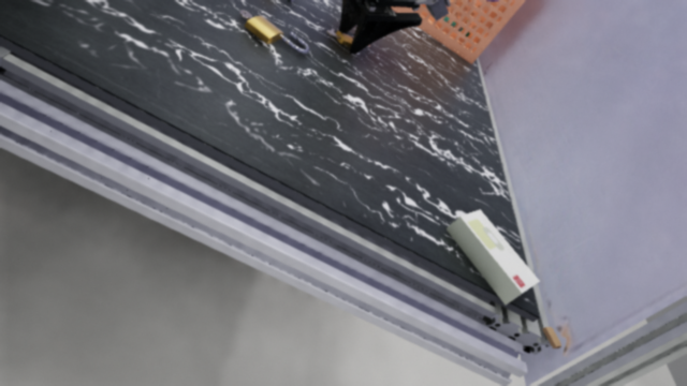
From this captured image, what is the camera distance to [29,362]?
0.96 metres

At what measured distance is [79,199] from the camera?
1259mm

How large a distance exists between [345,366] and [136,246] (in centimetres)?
63.6

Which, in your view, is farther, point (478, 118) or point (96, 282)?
point (96, 282)

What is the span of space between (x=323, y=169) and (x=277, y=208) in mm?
80

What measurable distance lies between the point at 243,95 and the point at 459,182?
0.34 m

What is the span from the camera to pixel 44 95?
460mm

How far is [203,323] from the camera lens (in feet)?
3.98

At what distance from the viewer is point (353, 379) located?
1.34 m

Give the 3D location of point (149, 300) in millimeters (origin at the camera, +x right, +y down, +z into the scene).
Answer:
(-461, 257, 1179)

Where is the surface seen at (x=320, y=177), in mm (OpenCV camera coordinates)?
(-26, -17, 549)

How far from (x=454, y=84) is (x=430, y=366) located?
3.021 feet

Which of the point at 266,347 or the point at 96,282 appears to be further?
the point at 266,347

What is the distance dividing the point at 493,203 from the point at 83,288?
0.91m

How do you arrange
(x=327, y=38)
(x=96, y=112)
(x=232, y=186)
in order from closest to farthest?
(x=96, y=112), (x=232, y=186), (x=327, y=38)

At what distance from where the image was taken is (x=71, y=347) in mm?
1020

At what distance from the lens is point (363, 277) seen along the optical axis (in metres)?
0.54

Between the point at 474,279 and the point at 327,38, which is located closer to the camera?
the point at 474,279

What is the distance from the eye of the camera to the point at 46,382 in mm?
957

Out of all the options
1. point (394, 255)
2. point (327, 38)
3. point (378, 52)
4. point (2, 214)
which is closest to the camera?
point (394, 255)

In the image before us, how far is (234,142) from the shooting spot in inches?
20.10

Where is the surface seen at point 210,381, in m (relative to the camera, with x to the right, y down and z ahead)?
(-0.302, 0.430, 1.129)

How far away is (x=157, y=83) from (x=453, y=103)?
57.6 cm
